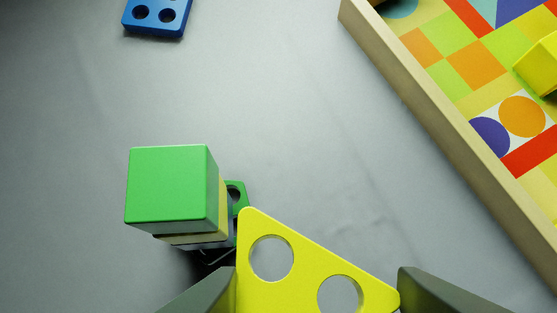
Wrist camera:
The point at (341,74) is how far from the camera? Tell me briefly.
It's 0.260 m away.
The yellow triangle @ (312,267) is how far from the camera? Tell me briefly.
It's 0.102 m away.
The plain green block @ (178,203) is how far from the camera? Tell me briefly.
It's 0.131 m away.
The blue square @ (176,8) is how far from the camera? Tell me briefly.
It's 0.268 m away.
